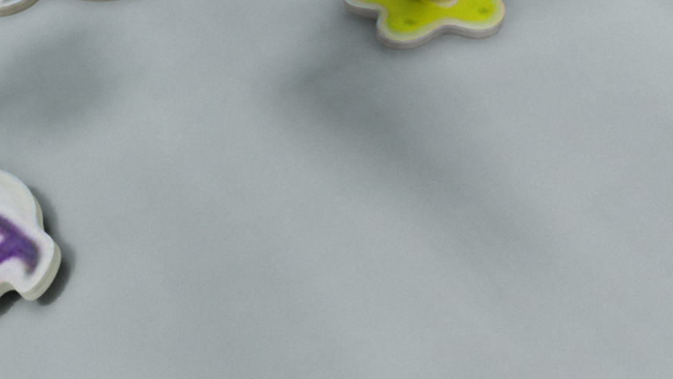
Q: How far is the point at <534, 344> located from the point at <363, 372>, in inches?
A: That's roughly 1.4 inches.
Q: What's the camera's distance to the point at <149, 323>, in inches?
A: Somewhere near 5.5 inches.
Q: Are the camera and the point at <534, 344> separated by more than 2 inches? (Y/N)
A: Y
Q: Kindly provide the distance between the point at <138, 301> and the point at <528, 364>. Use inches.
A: 3.4 inches
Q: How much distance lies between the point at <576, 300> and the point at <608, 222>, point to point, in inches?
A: ~0.9 inches
